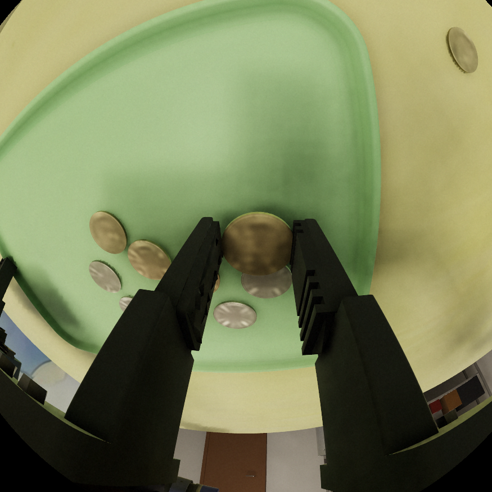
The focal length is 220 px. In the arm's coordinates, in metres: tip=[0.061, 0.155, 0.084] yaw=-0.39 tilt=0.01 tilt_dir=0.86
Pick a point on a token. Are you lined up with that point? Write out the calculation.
Token: at (156, 263)
Spot straight below the gripper: (258, 217)
Gap right in the picture: about -0.049 m
Gap up in the picture: about -0.026 m
Picture right, in the arm's axes = (cos(yaw), sin(yaw)) = (cos(-0.39), sin(-0.39)) = (0.925, -0.380)
Picture up, in the arm's axes = (-sin(yaw), cos(yaw)) = (0.380, 0.925)
Move = gap right * picture right + gap up * picture up = -0.049 * (0.925, -0.380) + (-0.026) * (0.380, 0.925) = (-0.055, -0.005) m
Target = tip + move = (0.061, 0.155) + (-0.055, -0.005) = (0.006, 0.150) m
Length of the move = sqrt((-0.055)^2 + (-0.005)^2) = 0.055 m
Lined up (within 0.02 m)? 0.055 >= 0.02, so no
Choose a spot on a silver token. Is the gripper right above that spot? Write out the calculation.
Silver token: at (241, 316)
Spot straight below the gripper: (258, 217)
Gap right in the picture: about -0.008 m
Gap up in the picture: about -0.060 m
Picture right, in the arm's axes = (cos(yaw), sin(yaw)) = (cos(-0.39), sin(-0.39)) = (0.925, -0.380)
Picture up, in the arm's axes = (-sin(yaw), cos(yaw)) = (0.380, 0.925)
Move = gap right * picture right + gap up * picture up = -0.008 * (0.925, -0.380) + (-0.060) * (0.380, 0.925) = (-0.030, -0.052) m
Target = tip + move = (0.061, 0.155) + (-0.030, -0.052) = (0.031, 0.103) m
Length of the move = sqrt((-0.030)^2 + (-0.052)^2) = 0.060 m
Lined up (within 0.02 m)? 0.060 >= 0.02, so no
